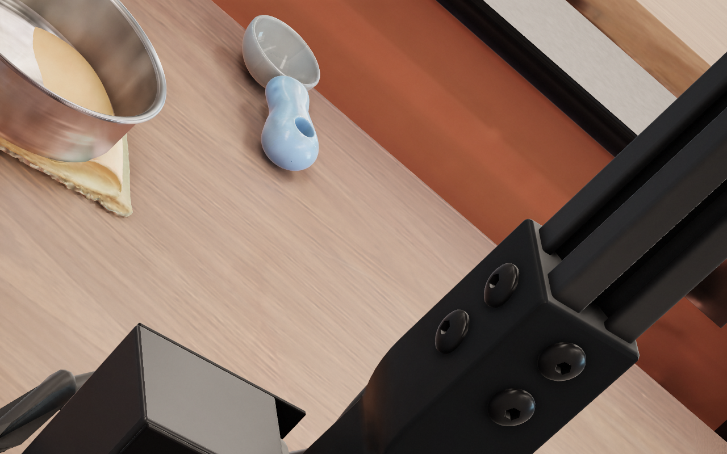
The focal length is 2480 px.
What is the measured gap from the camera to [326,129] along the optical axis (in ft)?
3.335

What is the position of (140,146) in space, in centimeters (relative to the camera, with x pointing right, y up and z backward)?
(-8.0, 2.9, -89.4)

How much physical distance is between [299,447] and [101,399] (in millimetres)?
352

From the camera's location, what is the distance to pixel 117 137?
0.839 m

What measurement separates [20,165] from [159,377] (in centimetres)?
37.1

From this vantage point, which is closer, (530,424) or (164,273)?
(530,424)

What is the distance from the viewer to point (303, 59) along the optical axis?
101.4cm

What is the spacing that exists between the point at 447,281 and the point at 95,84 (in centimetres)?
18.5

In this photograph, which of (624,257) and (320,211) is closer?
(624,257)

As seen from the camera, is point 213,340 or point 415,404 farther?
point 213,340

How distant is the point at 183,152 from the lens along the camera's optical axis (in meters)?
0.913

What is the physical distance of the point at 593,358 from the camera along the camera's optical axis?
1.484 feet

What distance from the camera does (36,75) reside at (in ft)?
2.831

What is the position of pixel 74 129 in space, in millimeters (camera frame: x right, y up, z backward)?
(-95, 32, -817)

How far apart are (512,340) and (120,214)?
413mm

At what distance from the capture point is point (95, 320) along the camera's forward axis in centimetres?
78.8

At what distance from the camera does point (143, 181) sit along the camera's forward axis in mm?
877

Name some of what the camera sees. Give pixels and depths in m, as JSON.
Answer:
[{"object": "scoop", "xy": [284, 88], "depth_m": 0.971}]
